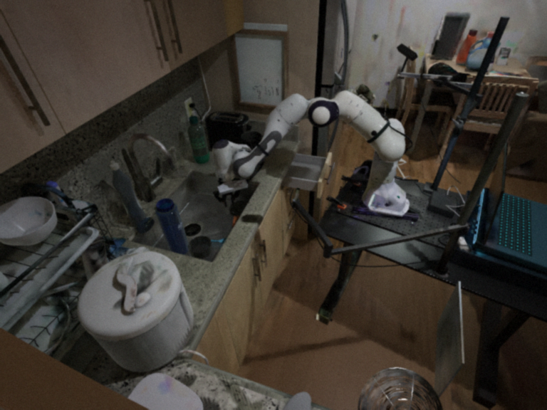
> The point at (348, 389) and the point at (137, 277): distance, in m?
1.33
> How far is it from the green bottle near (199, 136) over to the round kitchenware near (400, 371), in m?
1.35
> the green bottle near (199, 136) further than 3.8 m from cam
No
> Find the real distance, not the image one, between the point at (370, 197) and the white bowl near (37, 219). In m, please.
1.28
